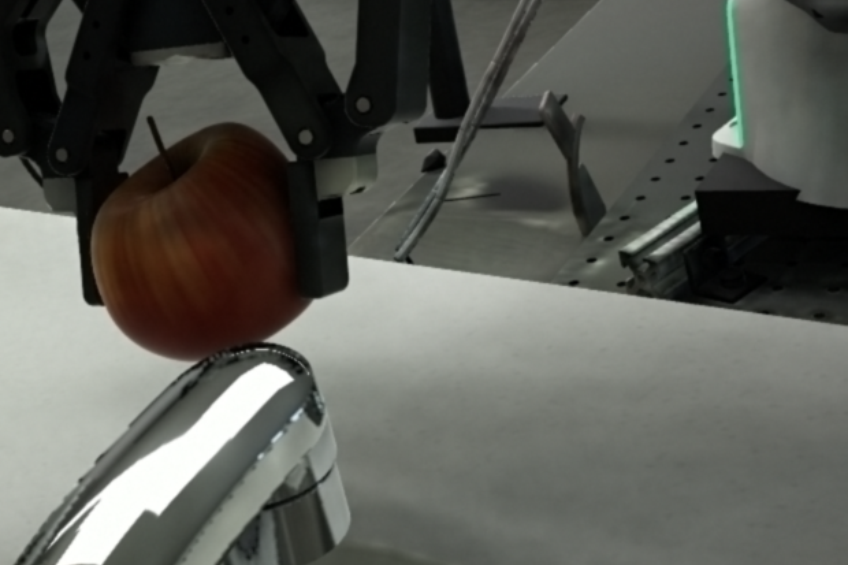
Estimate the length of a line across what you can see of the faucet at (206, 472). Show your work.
Physical span ≈ 4.1 cm
Edge pixels: (49, 515), (334, 438)
Span in pixels = √((334 - 49)² + (515 - 438)²) = 295 px
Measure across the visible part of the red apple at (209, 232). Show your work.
Physical span ≈ 5.6 cm
Edge pixels: (91, 253), (291, 218)
Span in pixels = √((291 - 91)² + (253 - 218)²) = 203 px
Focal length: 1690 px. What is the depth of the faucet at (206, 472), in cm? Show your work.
Depth = focal length · physical span / span in pixels = 1690 · 4.1 / 295 = 23.5 cm
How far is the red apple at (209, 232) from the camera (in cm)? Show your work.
Depth = focal length · physical span / span in pixels = 1690 · 5.6 / 203 = 46.6 cm
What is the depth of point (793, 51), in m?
0.763
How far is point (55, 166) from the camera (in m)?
0.483
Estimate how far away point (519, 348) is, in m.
0.542
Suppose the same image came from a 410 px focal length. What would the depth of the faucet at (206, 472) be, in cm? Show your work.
Depth = focal length · physical span / span in pixels = 410 · 4.1 / 295 = 5.7 cm
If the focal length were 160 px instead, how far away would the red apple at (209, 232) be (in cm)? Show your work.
Depth = focal length · physical span / span in pixels = 160 · 5.6 / 203 = 4.4 cm
